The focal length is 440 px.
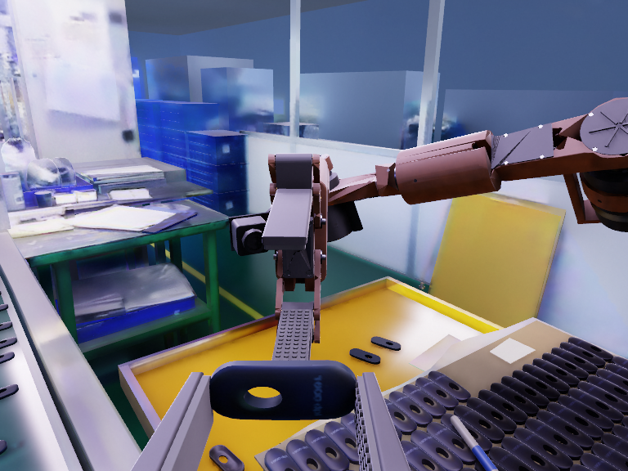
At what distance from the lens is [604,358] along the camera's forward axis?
57.9 cm

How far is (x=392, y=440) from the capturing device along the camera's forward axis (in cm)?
13.0

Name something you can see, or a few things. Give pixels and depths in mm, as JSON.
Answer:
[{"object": "marker pen", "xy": [489, 464], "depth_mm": 399}, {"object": "dark oblong slab", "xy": [578, 437], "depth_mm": 446}]

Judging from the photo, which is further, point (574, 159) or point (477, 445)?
point (477, 445)

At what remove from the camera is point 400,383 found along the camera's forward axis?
69.9 cm

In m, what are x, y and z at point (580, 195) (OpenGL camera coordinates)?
(0.276, 0.042, -0.456)

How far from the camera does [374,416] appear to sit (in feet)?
0.46

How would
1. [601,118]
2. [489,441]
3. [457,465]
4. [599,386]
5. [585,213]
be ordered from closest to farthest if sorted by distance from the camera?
[601,118] < [457,465] < [489,441] < [585,213] < [599,386]

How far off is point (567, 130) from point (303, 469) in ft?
1.25

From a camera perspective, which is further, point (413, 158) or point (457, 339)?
point (457, 339)

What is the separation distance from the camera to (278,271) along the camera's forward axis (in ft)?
1.05

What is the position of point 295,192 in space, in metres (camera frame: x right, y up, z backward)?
(-0.011, 0.026, -0.268)

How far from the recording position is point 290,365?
16.2 cm

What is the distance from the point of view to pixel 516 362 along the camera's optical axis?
57.5cm

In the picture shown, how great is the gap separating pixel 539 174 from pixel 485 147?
5.4cm

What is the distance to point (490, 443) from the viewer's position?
43.6 cm

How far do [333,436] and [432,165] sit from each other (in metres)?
0.28

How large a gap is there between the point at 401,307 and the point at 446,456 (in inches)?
20.75
